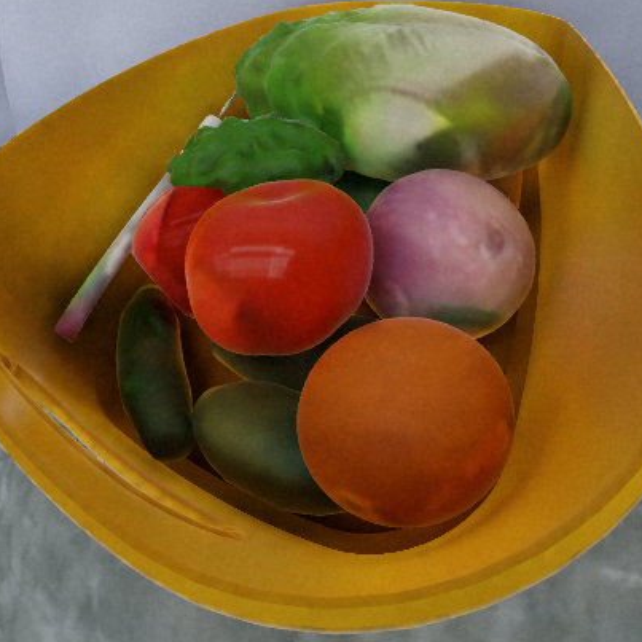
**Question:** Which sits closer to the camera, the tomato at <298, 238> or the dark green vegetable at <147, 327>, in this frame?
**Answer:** tomato

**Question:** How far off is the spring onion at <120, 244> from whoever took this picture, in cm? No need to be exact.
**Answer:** 16

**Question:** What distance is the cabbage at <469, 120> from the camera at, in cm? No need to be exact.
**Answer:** 13

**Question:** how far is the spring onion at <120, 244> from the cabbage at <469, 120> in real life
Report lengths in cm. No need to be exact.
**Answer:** 15

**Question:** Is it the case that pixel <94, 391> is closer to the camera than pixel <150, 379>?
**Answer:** nope

